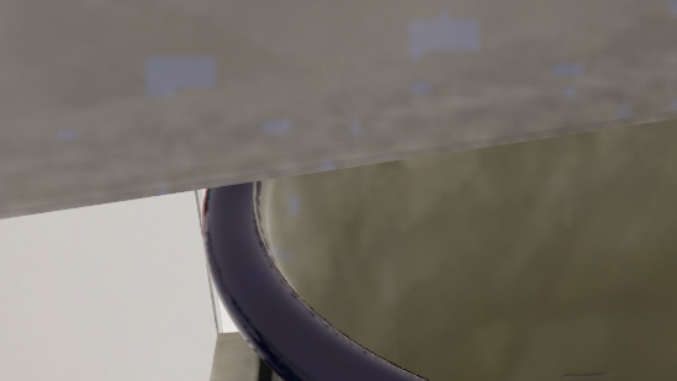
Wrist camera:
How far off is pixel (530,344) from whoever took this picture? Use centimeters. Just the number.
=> 20
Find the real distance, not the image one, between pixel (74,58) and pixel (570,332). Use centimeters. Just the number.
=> 13
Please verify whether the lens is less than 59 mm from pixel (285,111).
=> nope
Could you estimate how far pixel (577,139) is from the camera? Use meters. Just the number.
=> 0.18
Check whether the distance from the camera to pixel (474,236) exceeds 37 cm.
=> nope
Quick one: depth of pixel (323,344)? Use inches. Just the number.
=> 5
